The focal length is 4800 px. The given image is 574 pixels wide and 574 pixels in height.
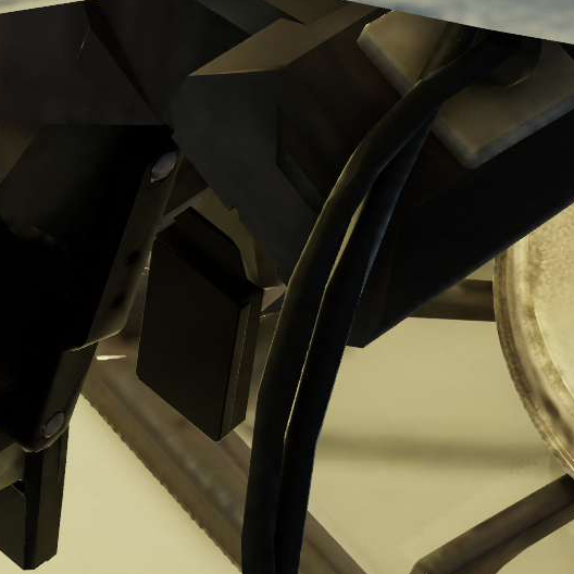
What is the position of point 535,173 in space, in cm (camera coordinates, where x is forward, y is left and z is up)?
(66.4, -3.4, 1.6)

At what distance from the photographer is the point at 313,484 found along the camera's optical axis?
41.03 inches

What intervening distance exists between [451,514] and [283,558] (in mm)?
415

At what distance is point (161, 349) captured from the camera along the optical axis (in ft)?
2.783

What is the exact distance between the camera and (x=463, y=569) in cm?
96.2

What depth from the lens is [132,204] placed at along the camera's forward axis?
0.757m

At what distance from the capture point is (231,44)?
720 millimetres

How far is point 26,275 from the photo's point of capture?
2.546 ft

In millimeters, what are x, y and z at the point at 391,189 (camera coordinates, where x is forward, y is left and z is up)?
(635, -14, 13)

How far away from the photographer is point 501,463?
1046 millimetres

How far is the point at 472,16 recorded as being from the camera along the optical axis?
394mm

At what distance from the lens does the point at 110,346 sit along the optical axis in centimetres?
101.9

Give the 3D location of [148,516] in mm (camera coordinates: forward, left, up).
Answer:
(1004, 29, -48)
